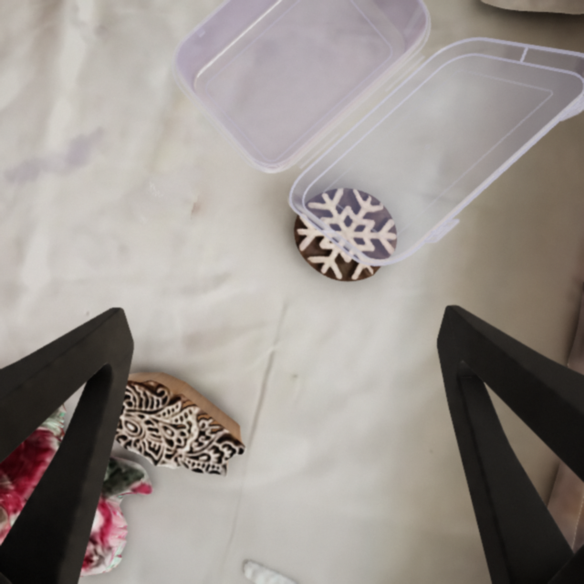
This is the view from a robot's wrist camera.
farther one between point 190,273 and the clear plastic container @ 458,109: point 190,273
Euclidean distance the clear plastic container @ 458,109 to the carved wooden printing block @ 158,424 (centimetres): 24
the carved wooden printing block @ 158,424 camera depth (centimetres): 26
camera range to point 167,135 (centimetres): 28
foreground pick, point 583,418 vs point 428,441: point 583,418
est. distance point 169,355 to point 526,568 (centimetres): 24
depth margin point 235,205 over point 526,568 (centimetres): 20
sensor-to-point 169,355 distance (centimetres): 29
